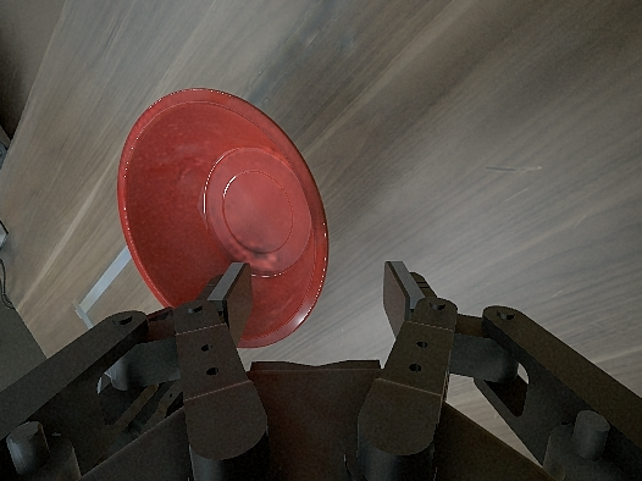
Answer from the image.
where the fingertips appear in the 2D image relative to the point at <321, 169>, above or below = below
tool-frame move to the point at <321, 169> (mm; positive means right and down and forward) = (2, -26, 209)
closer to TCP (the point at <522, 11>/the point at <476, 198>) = point at <476, 198>
